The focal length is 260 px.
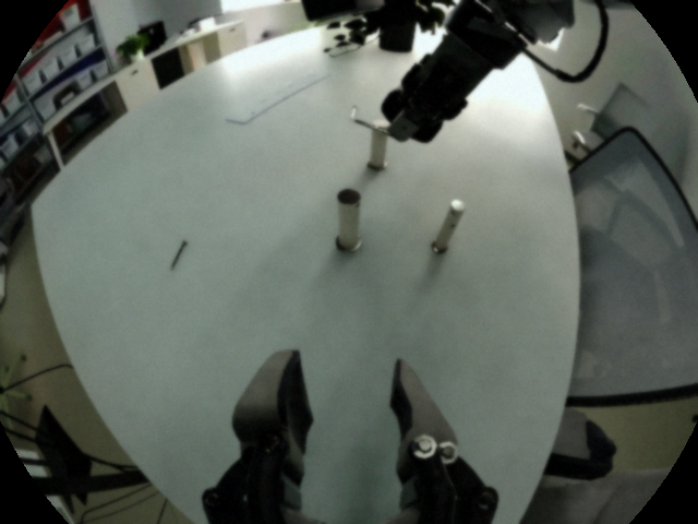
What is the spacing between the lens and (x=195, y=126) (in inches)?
16.63

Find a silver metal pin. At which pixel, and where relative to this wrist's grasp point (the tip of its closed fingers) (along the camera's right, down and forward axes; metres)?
(349,242), offset (0.000, -0.065, 0.128)

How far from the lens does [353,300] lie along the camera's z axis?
0.233m

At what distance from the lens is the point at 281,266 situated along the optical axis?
25.1cm

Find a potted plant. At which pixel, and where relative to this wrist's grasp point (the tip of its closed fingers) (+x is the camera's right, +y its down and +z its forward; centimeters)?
[402,25], offset (17.0, -79.3, 46.5)

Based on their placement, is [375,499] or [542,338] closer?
[375,499]

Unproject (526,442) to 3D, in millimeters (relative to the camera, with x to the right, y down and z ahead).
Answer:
(156, 159, 157)

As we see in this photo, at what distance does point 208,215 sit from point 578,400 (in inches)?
18.31

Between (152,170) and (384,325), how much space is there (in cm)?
44.7

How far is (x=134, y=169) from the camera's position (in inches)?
14.14

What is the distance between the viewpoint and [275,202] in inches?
11.70

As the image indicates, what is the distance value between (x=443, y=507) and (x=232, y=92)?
0.735m

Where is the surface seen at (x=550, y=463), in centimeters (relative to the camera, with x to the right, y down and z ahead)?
(52.4, 52.4, 39.9)

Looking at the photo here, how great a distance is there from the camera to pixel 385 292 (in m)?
0.238

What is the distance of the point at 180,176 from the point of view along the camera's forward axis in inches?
13.17

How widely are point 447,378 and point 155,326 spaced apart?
28.1 centimetres

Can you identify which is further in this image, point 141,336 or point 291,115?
point 291,115

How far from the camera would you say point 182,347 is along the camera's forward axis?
0.204 m
